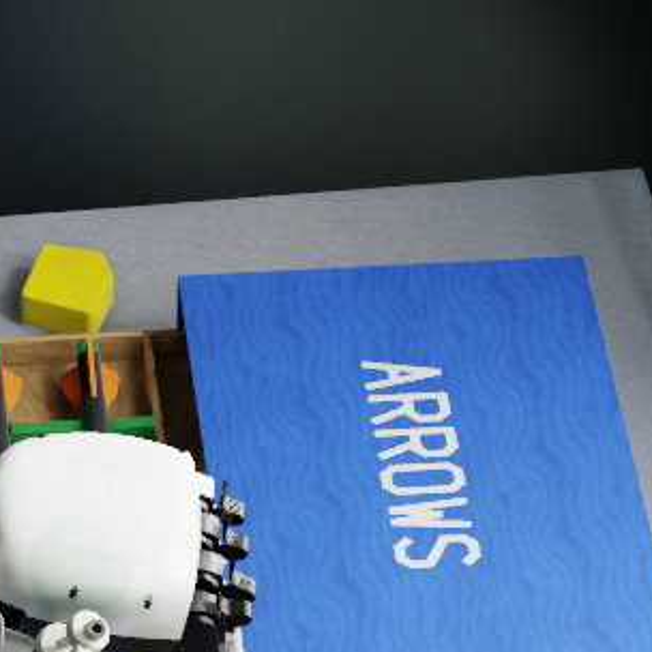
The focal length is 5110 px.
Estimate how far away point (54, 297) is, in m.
2.543
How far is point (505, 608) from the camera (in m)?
2.312
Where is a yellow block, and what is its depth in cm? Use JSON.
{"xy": [56, 299], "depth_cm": 254.1}
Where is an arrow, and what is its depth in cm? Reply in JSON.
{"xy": [89, 376], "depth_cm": 247.2}
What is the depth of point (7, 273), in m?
2.589
